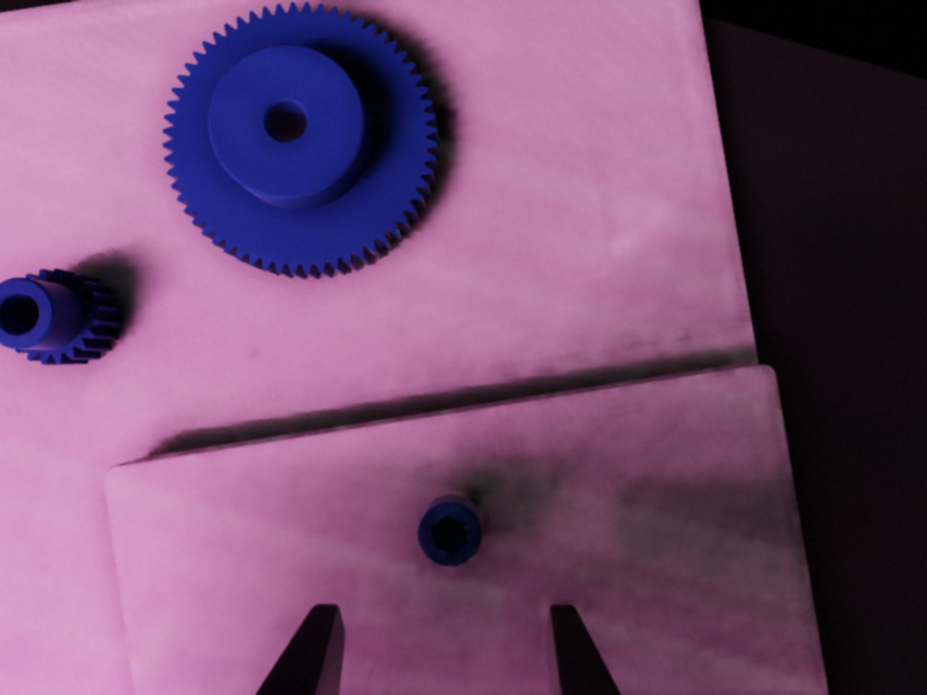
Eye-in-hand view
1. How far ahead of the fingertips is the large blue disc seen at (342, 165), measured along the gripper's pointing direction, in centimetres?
About 7.1 centimeters.
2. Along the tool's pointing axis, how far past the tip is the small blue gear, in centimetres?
Something like 6.0 centimeters.
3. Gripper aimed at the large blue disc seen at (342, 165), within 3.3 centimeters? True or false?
False
